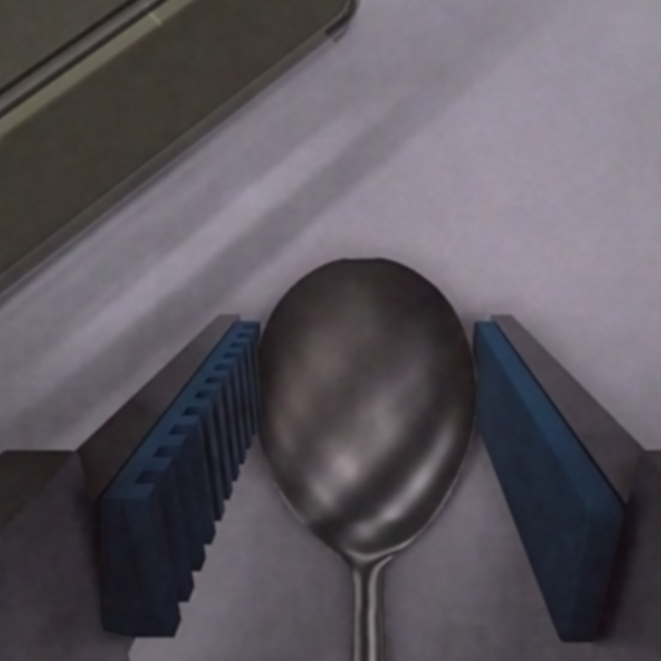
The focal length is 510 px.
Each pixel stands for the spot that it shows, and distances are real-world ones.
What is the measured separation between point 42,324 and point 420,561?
0.085 meters

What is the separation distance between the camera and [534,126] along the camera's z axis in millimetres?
107

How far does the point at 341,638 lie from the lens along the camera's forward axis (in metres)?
0.084

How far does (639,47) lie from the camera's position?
0.110 meters

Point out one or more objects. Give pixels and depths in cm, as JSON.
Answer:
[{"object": "silver metal spoon", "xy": [404, 361], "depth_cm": 8.7}]

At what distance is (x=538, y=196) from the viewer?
10.3 centimetres

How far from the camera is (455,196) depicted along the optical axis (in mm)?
104

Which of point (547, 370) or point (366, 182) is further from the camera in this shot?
point (366, 182)

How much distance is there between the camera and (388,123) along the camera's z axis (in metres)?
0.110

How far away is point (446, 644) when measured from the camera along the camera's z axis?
0.268ft

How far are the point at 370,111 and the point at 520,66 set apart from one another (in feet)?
0.115

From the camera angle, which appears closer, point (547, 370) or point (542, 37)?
point (547, 370)

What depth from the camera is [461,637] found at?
0.082 m

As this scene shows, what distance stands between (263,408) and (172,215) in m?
0.048

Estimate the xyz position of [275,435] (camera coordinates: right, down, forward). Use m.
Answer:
(-0.009, 0.018, 0.088)

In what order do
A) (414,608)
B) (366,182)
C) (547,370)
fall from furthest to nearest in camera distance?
(366,182)
(414,608)
(547,370)

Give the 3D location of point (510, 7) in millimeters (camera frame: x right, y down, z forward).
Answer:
(41, -74, 116)

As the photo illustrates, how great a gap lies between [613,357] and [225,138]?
91 millimetres
